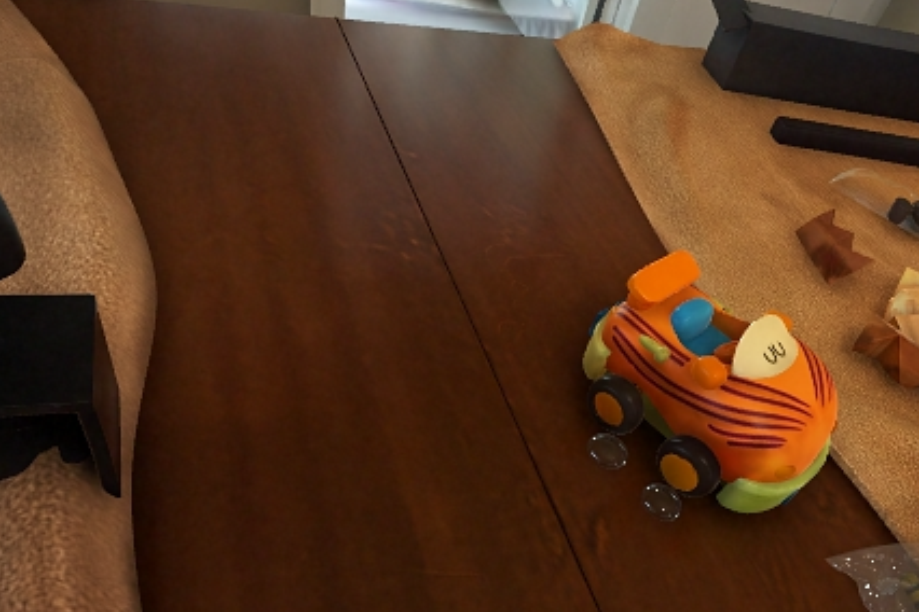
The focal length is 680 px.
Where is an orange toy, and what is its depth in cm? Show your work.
Position in the image: (758, 412)
Edge pixels: (617, 303), (813, 475)
Apparent size = √((813 - 617)² + (475 - 303)²) = 261 px
Actual size ≈ 11.8 cm
Distance from the camera = focal length · actual size / apparent size = 680 · 11.8 / 261 = 30.7 cm
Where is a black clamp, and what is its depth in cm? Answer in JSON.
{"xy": [9, 378], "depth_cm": 19.6}
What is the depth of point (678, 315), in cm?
31.6
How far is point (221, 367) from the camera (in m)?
0.307
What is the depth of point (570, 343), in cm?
37.1
